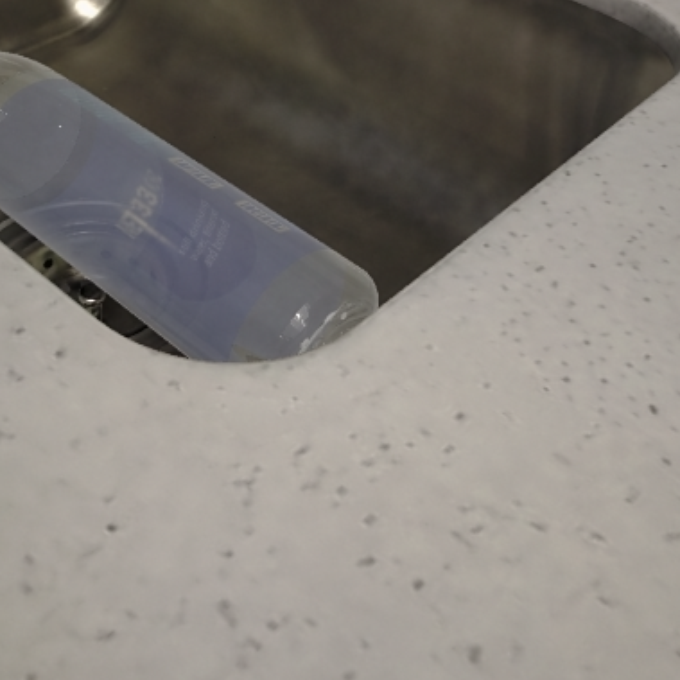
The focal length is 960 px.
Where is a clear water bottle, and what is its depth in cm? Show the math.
Position in the image: (13, 130)
Edge pixels: (84, 274), (168, 143)
Size in the image = √((168 - 84)² + (274 - 143)²) = 156 px
True size ≈ 6.8 cm
Depth = focal length · true size / size in the image = 960 · 6.8 / 156 = 41.8 cm
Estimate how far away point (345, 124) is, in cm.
53.0
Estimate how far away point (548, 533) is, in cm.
19.6
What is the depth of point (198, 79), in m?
0.579
